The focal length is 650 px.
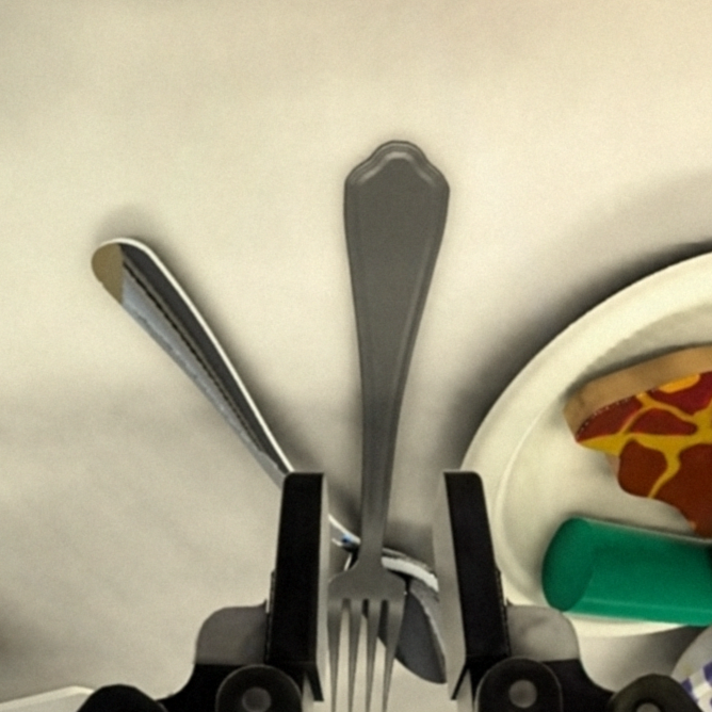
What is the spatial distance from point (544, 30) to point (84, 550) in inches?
8.07

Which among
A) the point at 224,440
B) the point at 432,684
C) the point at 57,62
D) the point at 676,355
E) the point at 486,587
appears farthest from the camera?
the point at 432,684

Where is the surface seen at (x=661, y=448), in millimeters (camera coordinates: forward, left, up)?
(151, -78, -23)

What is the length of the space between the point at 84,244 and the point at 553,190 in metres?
0.107

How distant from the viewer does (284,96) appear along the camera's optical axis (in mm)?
122

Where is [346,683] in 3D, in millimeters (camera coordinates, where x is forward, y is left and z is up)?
(249, 4, -138)

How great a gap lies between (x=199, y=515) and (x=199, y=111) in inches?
4.72

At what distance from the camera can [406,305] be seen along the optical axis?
14.5 cm

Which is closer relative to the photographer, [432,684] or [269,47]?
[269,47]

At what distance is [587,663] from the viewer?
9.59 inches

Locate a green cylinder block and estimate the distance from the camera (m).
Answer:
(678,565), 0.171 m

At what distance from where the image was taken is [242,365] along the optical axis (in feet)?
0.521

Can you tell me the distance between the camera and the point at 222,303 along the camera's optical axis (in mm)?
149

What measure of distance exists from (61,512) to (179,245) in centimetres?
10.7

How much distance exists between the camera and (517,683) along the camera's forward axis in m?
0.080

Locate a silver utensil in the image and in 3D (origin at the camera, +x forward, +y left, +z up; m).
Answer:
[391,217], at (0.134, -0.008, 0.029)

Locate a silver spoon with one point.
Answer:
(145, 304)

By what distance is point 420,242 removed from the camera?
13.7cm

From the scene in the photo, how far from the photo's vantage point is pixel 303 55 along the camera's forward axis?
118 millimetres

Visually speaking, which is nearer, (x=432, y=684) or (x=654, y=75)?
(x=654, y=75)
